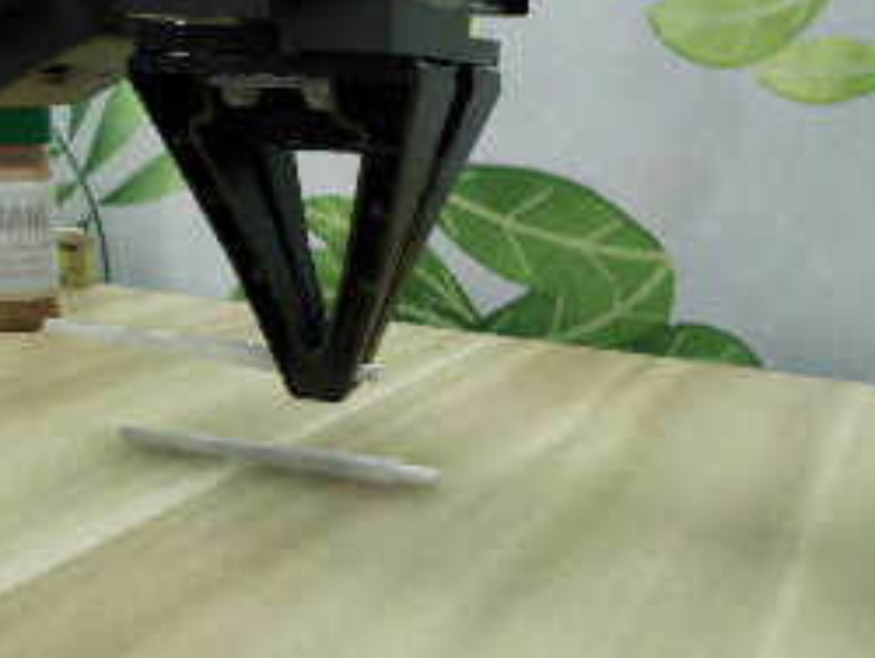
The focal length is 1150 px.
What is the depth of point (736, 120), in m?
0.422
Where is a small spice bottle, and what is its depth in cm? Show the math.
Position in the image: (1, 243)
Edge pixels: (3, 147), (11, 335)
Size in the image = √((11 - 3)² + (335 - 147)²) = 188 px
Physical size ≈ 7.0 cm
Depth = focal length × physical size / size in the image = 1150 × 7.0 / 188 = 42.8 cm
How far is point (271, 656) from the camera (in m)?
0.203
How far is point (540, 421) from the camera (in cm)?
35.5
